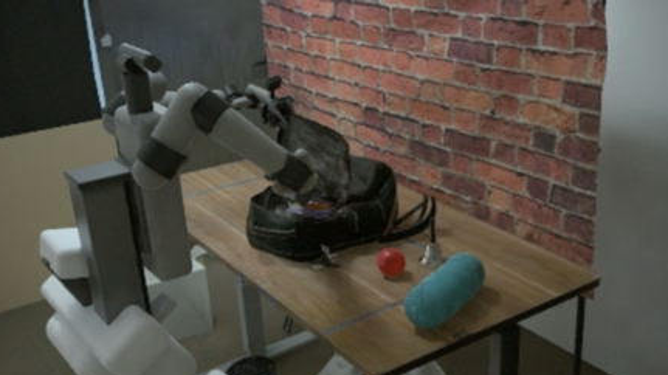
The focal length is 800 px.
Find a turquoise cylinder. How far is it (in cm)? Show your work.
Position in the image: (453, 275)
Opposite edges: (431, 274), (459, 308)
Span in the image = sqrt((459 - 431)^2 + (308 - 274)^2) = 44 px
Physical span ≈ 10.4 cm
Depth = focal length * physical span / span in the image = 800 * 10.4 / 44 = 189.1 cm
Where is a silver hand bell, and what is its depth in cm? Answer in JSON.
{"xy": [434, 251], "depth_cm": 216.9}
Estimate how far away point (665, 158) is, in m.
2.70
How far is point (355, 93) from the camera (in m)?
2.77
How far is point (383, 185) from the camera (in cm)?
234.6
